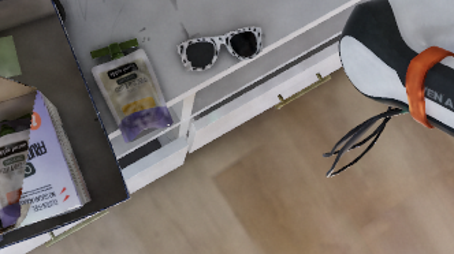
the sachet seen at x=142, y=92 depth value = 30.0 inches
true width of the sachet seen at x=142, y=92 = 3.0 inches
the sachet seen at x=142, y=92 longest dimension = 5.1 inches
